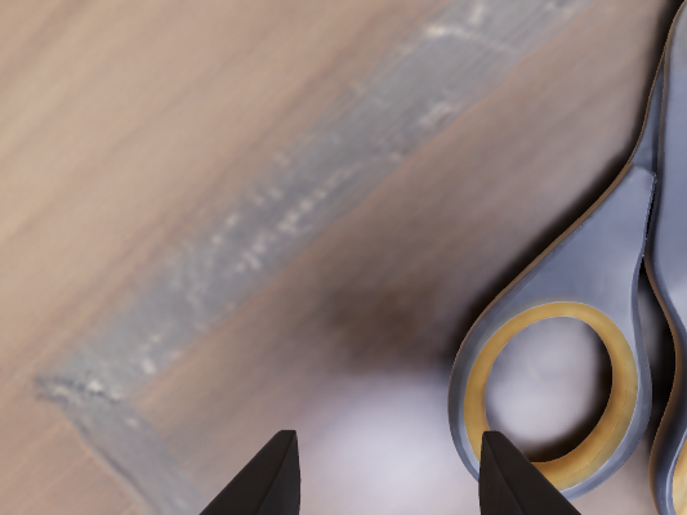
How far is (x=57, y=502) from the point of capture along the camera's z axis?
0.599 feet

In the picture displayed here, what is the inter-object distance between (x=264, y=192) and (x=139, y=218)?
0.111ft

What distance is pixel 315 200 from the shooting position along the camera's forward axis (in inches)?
5.92

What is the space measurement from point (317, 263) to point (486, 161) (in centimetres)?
4.6

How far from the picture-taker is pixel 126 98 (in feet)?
0.51

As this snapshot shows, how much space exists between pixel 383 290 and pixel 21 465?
0.12 metres

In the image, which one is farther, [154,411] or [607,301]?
[154,411]

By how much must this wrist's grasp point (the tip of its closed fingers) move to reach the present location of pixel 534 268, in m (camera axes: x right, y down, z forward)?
(0.032, -0.033, 0.021)

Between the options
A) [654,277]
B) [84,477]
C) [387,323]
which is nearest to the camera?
[654,277]

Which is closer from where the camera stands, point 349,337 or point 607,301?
point 607,301

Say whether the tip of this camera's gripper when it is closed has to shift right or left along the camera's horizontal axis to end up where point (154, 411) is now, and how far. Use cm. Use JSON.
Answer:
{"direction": "left", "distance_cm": 5.8}

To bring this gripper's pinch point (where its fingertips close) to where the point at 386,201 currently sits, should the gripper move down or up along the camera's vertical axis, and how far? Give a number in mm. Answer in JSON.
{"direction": "up", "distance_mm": 48}

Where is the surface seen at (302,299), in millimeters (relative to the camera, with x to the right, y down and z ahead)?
(-10, 10, 156)

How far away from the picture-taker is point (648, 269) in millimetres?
129

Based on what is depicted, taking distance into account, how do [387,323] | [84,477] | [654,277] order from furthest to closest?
1. [84,477]
2. [387,323]
3. [654,277]

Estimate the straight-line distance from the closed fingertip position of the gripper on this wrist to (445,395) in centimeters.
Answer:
4.4

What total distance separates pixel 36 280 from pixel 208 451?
0.06 meters

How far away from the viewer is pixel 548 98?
135 mm

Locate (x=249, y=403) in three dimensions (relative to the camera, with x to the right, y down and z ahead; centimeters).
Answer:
(-2.4, 3.7, 16.4)

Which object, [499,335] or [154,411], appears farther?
[154,411]

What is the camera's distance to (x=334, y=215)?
15.0cm

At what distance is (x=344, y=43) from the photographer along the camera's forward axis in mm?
143

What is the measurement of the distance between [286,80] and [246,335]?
0.206 feet

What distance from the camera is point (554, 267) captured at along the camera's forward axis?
13.1cm

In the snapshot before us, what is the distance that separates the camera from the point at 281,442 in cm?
10.2

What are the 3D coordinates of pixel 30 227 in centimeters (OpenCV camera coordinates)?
(-8.2, -0.8, 16.9)

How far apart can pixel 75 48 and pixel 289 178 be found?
0.203ft
